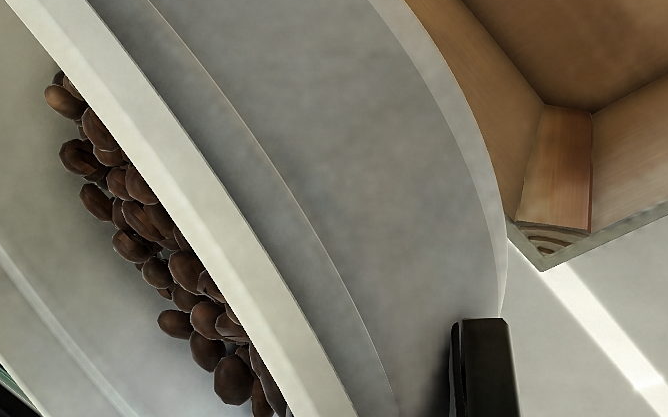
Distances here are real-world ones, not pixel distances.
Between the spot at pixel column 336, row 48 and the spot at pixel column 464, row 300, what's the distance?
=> 1.4 inches
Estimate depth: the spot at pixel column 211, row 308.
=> 6.8 inches
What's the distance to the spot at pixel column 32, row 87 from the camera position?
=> 7.4 inches
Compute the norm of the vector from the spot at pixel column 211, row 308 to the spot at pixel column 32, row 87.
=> 2.5 inches
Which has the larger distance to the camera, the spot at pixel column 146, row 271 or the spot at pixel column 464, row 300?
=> The spot at pixel column 146, row 271
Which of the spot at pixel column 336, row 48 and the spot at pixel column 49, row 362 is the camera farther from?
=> The spot at pixel column 49, row 362
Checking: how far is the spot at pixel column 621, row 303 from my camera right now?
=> 11.5 inches
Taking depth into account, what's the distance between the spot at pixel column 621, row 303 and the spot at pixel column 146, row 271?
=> 7.0 inches
